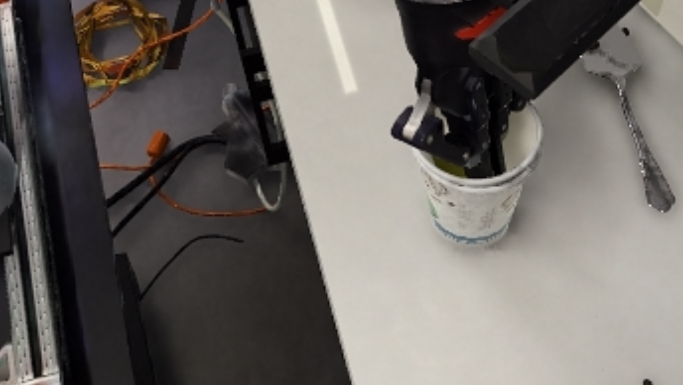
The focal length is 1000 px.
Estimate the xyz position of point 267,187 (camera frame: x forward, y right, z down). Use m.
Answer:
(1.837, -0.138, -0.010)

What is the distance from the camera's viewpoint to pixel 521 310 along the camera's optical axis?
0.76 meters

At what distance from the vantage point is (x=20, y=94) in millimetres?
966

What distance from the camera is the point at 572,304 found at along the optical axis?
2.498 ft

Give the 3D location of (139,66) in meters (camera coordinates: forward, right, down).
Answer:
(1.978, -0.407, -0.254)

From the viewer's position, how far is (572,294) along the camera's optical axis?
76.5cm

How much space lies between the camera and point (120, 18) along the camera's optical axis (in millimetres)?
2074

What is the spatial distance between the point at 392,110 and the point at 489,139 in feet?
0.64

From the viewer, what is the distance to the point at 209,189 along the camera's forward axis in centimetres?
184.4

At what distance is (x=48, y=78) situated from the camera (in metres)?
1.02

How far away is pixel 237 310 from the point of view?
171.8 centimetres

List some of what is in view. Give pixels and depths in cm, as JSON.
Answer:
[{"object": "metal cake server", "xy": [614, 50], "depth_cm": 85.9}]
